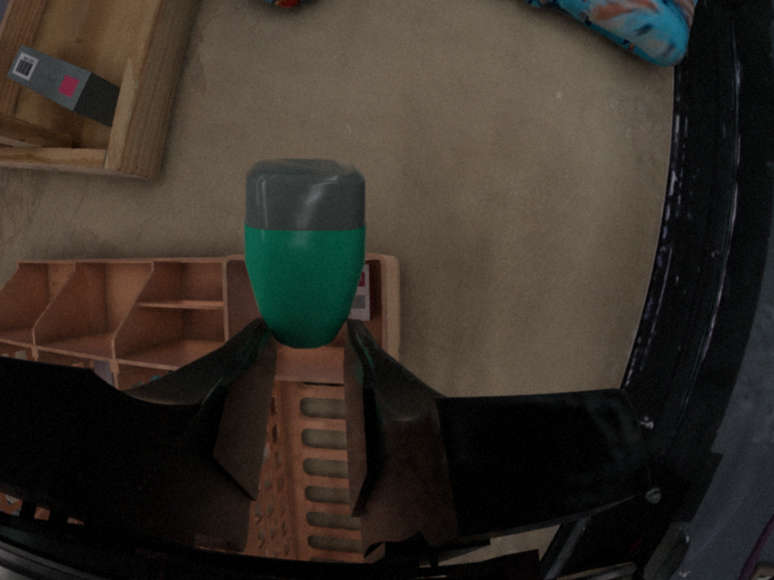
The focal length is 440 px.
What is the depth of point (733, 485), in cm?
21.9
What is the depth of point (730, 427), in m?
0.225
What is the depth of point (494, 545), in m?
0.270
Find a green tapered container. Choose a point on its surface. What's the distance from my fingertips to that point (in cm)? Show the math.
Where the fingertips would meet: at (307, 306), depth ≈ 14.2 cm
Green tapered container: at (316, 292), depth ≈ 12.0 cm
Ahead = object depth - fingertip depth = 12.0 - 14.2 = -2.2 cm
Right of the fingertips ≈ 0.4 cm
Down from the fingertips ≈ -0.7 cm
Total distance = √(ahead² + right² + down²) = √((-2.2)² + 0.4² + (-0.7)²) = 2.3 cm
